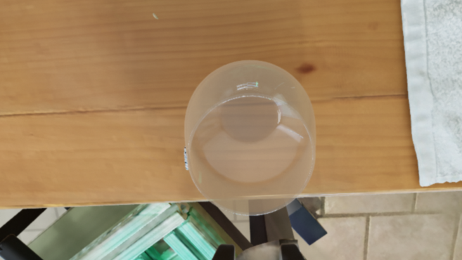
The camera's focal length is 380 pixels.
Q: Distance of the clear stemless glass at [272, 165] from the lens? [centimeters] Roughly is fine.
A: 30 cm from the camera.
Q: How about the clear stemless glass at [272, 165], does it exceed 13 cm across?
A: nope
